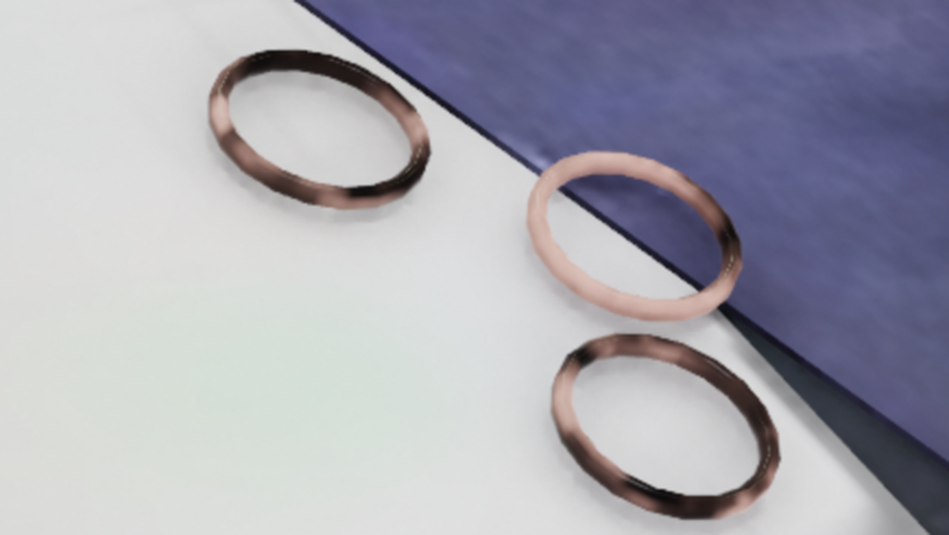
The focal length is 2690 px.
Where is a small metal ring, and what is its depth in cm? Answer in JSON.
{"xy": [256, 60], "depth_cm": 28.4}
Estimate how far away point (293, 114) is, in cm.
28.5
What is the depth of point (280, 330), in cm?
25.9
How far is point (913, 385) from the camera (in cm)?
28.6
